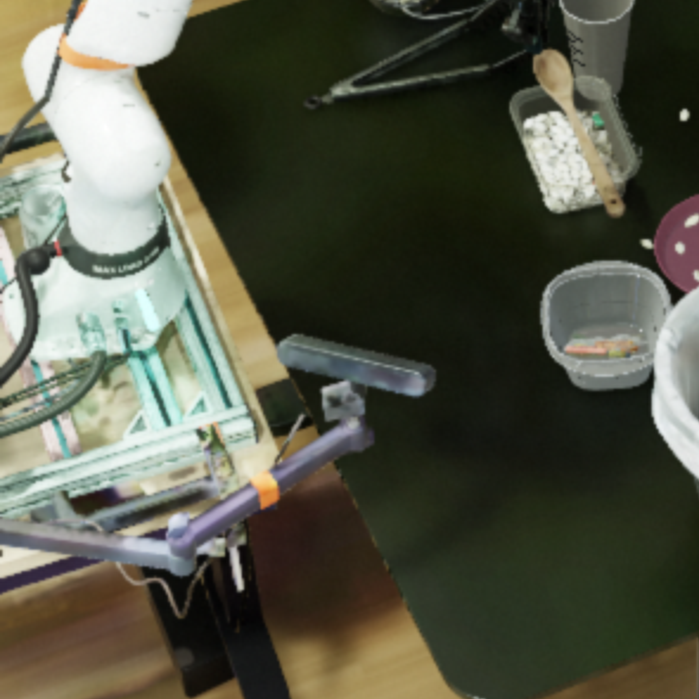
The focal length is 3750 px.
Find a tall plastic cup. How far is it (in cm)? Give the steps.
Location: (593, 3)
Opposite edges: (564, 25), (627, 34)
Size in the image = sqrt((627 - 564)^2 + (34 - 25)^2) = 64 px
Physical size ≈ 8.4 cm
Distance = focal length * physical size / size in the image = 3750 * 8.4 / 64 = 492.2 cm
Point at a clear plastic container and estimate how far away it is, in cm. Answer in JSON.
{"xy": [605, 105], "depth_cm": 490.8}
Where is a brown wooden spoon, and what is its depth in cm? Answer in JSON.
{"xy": [550, 74], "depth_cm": 492.2}
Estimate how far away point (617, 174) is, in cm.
486.1
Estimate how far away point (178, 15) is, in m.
4.286
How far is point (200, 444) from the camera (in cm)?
449.7
